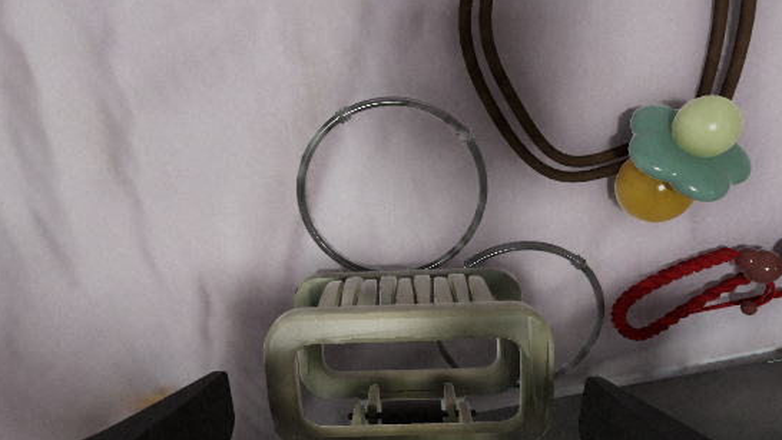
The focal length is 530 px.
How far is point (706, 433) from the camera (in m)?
0.12
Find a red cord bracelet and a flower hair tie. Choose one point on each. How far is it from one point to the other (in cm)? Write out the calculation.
Red cord bracelet: at (754, 265), depth: about 12.8 cm
Flower hair tie: at (703, 172), depth: about 10.1 cm
Difference in the image plane: about 3.4 cm
Depth difference = 12.8 - 10.1 = 2.7 cm
Total distance = sqrt(difference in the image plane^2 + depth difference^2) = sqrt(3.4^2 + 2.7^2) = 4.3 cm
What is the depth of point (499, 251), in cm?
13.2
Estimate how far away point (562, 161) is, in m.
0.12
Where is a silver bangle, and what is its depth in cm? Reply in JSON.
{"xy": [463, 135], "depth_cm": 11.9}
